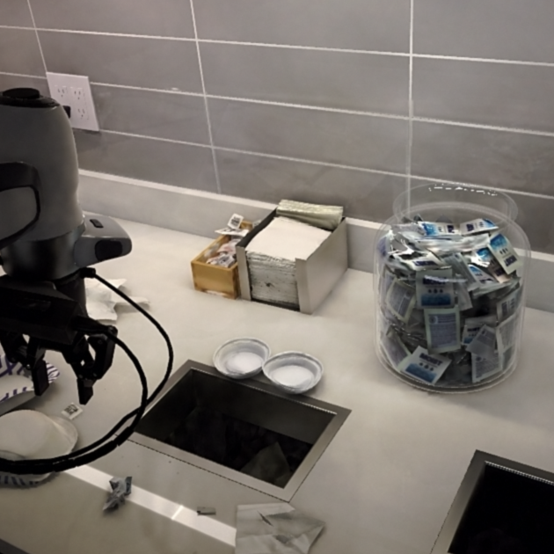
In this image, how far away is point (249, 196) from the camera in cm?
144.8

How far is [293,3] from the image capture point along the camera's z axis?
1187 mm

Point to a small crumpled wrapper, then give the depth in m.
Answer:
[118,484], 0.949 m

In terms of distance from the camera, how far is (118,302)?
4.433 feet

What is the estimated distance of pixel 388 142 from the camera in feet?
4.037

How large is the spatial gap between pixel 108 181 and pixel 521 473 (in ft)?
3.470

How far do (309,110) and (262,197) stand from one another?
222 mm

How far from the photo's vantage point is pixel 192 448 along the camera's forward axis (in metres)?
1.312

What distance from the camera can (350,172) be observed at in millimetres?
1300

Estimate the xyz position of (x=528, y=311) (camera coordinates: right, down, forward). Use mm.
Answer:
(421, 58, 1229)

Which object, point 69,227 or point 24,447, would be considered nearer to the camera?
point 69,227

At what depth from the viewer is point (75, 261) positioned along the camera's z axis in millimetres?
746

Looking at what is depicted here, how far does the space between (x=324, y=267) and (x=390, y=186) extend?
18.1cm

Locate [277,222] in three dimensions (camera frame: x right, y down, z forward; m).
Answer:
(0.001, -0.099, 1.344)

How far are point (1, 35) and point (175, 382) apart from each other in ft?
2.976

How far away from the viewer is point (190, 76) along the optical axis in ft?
4.488

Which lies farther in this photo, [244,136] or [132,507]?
[244,136]

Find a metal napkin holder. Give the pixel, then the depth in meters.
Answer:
(310, 280), 1.240 meters

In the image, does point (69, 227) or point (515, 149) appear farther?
point (515, 149)
